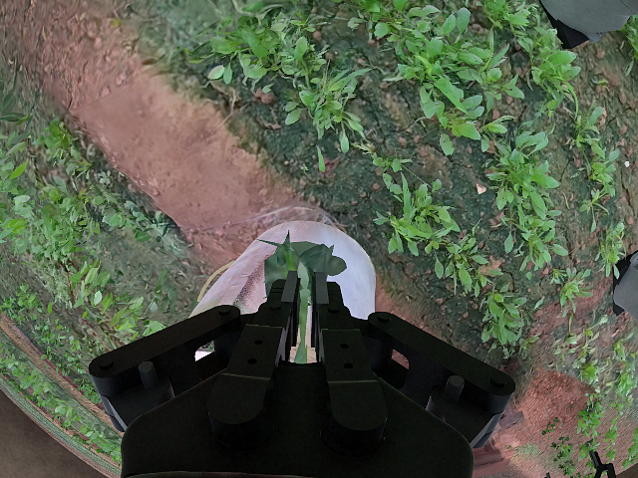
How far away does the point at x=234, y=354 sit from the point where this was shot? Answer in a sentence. Looking through the camera, the point at x=234, y=354 is about 7.8cm away.
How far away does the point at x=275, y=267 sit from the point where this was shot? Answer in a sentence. Measured from the camera, the point at x=275, y=267 is 16.5cm away.
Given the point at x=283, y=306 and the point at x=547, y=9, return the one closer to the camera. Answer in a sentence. Looking at the point at x=283, y=306 and the point at x=547, y=9, what sits nearer the lens is the point at x=283, y=306.
